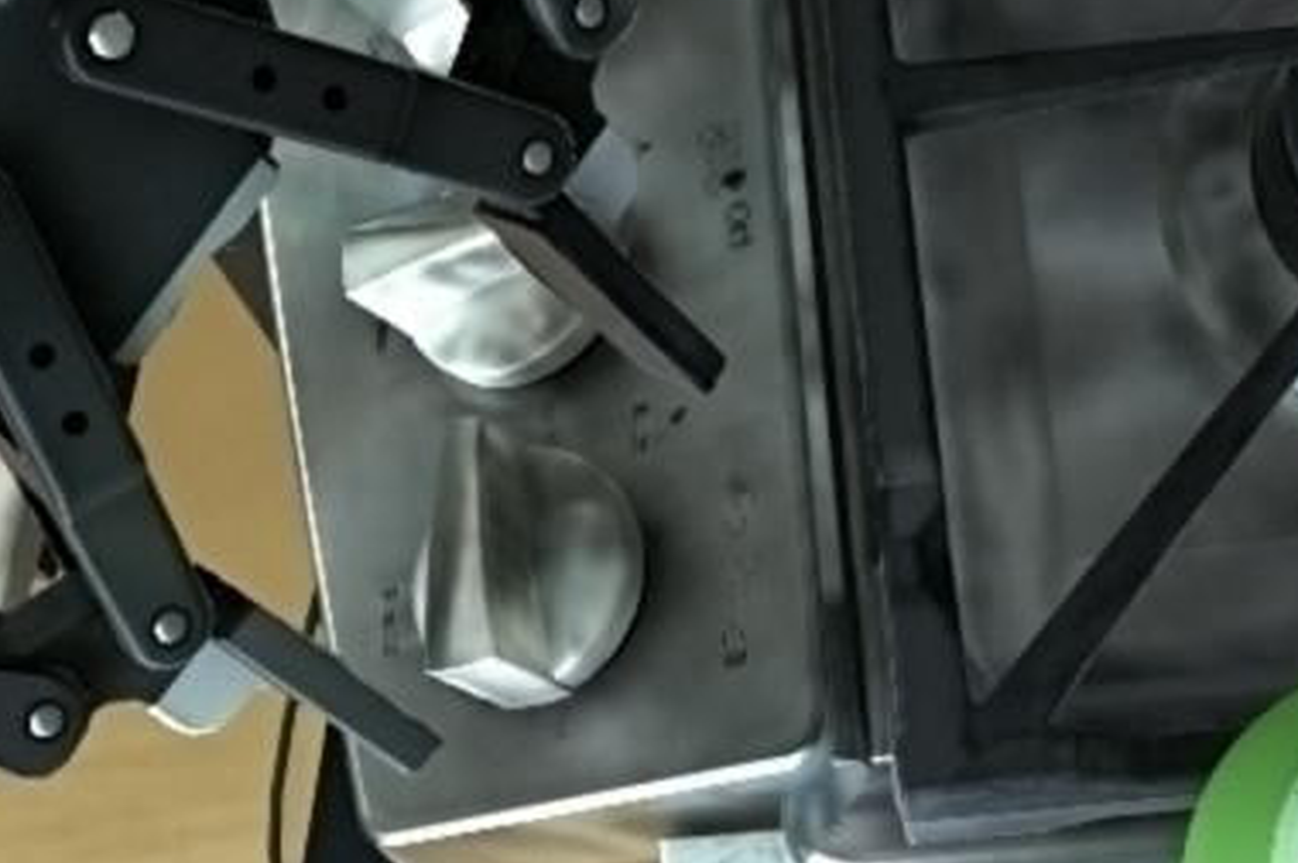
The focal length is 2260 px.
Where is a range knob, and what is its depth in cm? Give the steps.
Location: (556, 587)
Opposite edges: (504, 708), (558, 448)
Span in the image = √((558 - 504)² + (708 - 448)²) = 266 px
True span ≈ 5.4 cm
Depth = focal length × true span / span in the image = 2260 × 5.4 / 266 = 45.9 cm
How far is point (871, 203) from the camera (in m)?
0.455
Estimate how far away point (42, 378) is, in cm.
25.9
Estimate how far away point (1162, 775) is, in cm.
41.9
